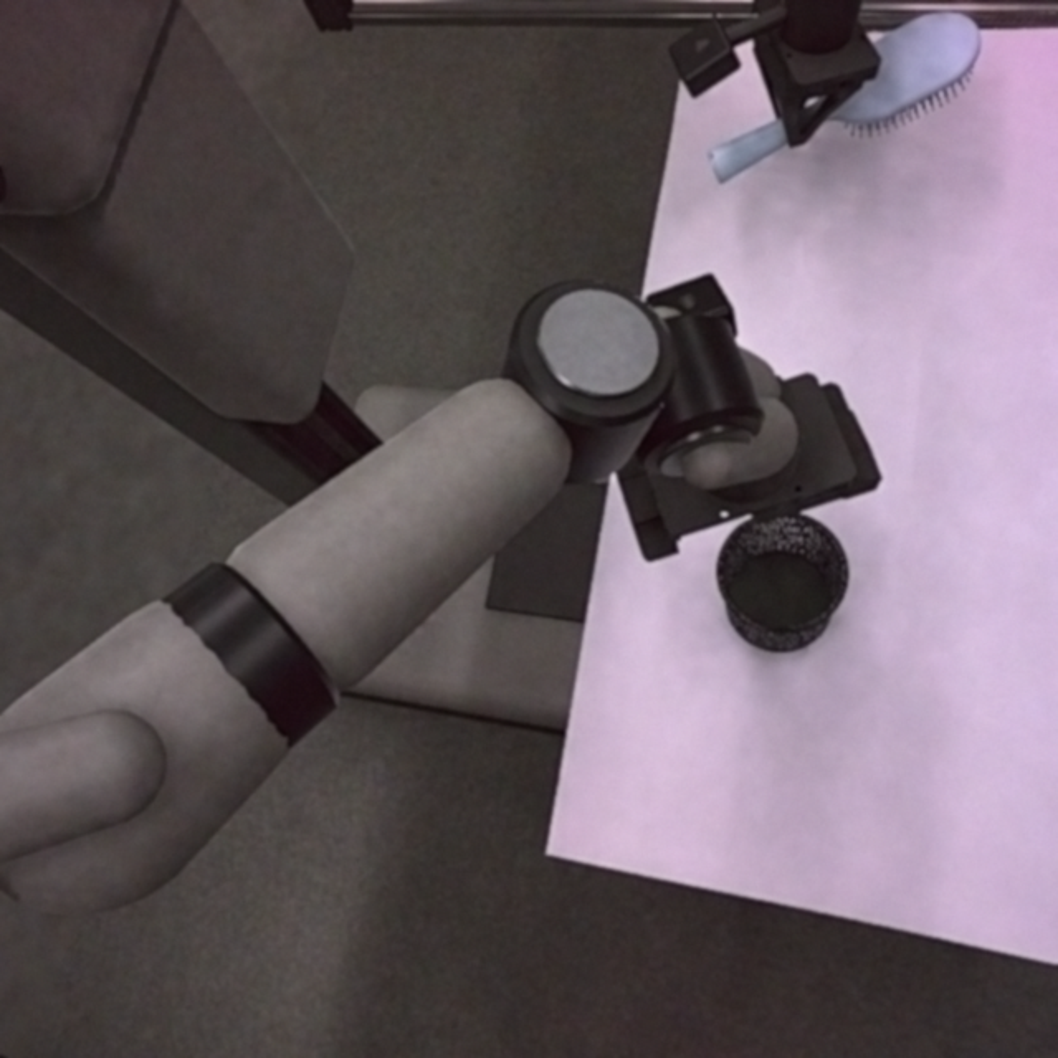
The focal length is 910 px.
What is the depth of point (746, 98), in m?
0.888
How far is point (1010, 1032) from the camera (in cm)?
113.6
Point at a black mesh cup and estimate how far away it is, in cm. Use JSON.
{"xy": [797, 602], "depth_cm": 73.0}
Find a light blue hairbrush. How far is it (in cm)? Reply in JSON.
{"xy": [936, 60], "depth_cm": 71.4}
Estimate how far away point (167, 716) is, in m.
0.256
